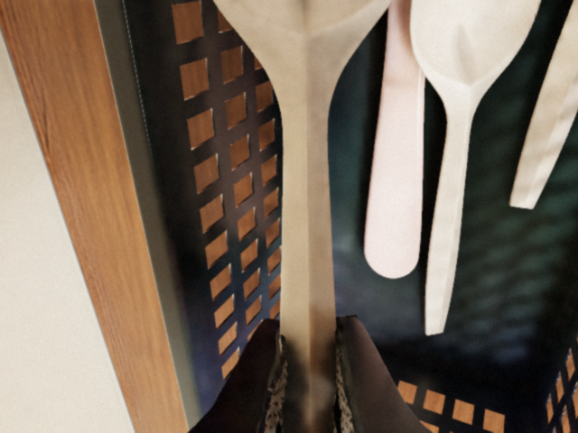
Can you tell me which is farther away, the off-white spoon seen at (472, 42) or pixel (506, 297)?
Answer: I think pixel (506, 297).
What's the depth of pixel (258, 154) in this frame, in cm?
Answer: Somewhere near 14.0 centimetres.
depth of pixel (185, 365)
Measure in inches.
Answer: About 5.4 inches from the camera.
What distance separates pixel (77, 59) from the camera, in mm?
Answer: About 215 millimetres.
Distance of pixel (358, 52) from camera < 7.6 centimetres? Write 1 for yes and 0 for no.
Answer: 0
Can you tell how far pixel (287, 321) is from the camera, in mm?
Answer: Its depth is about 85 millimetres.
